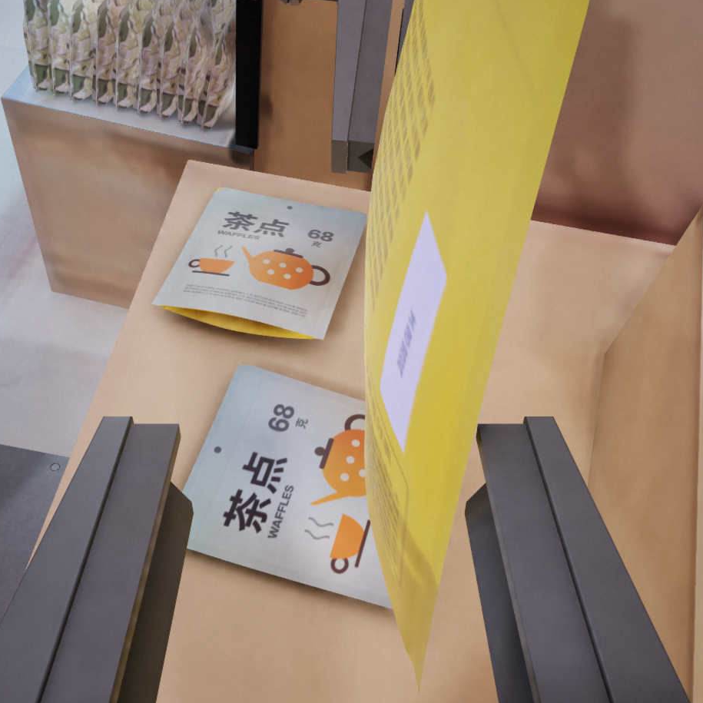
Query: Please tell me whether the surface at (611, 607) or the surface at (562, 349) is farther from the camera. Tell me briefly.
Result: That's the surface at (562, 349).
Query: ok so the surface at (223, 363) and the surface at (630, 286), which one is further away from the camera in this shot
Tell me briefly.
Result: The surface at (630, 286) is further away.
Query: how far away is the surface at (678, 313) from the camera in this shot
Use centimetres. A rough figure will do. Tell me briefly.
Result: Close to 53 centimeters.
Query: Taking depth into account, what's the distance between the surface at (562, 349) and the surface at (678, 313), in centimetres? A rough figure will do. Tell me briefly.
Result: About 17 centimeters.
Query: Estimate the distance from the camera to the surface at (373, 550). Use centimetres. A rough figure will do. Tell me briefly.
Result: It's roughly 52 centimeters from the lens.
Query: Estimate depth: the surface at (695, 569). Use centimetres. A rough figure will do. Tell me briefly.
Result: That's 37 centimeters.
